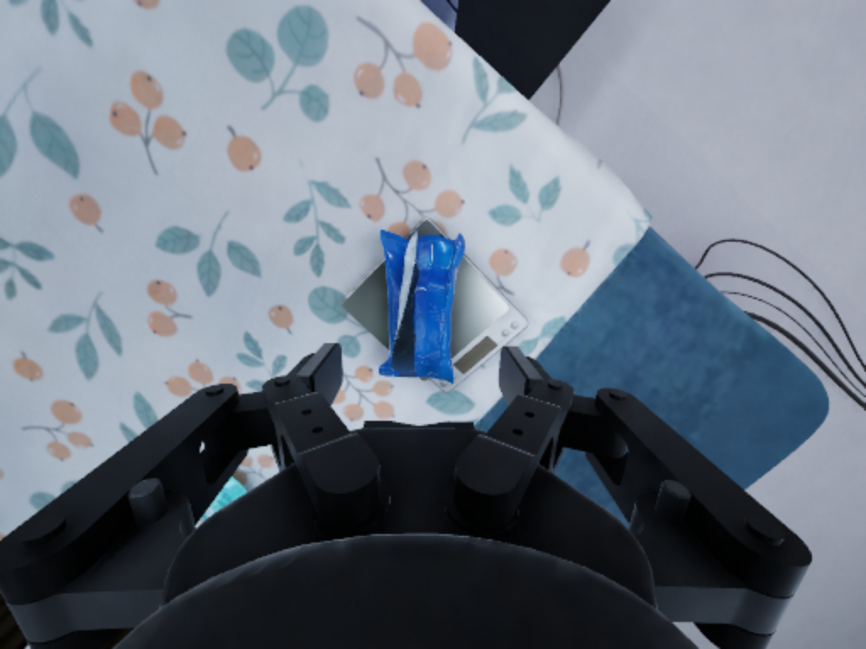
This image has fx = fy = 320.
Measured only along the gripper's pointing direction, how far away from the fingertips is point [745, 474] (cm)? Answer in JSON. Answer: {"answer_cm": 12.2}
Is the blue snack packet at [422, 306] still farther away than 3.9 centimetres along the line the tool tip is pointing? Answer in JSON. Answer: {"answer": true}
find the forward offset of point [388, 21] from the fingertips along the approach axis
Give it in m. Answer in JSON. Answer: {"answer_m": 0.122}
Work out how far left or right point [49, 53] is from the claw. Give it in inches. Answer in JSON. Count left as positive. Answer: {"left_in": 10.0}
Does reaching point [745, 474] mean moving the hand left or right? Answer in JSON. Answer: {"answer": "right"}
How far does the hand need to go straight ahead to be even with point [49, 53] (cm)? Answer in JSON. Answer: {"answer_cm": 12.4}
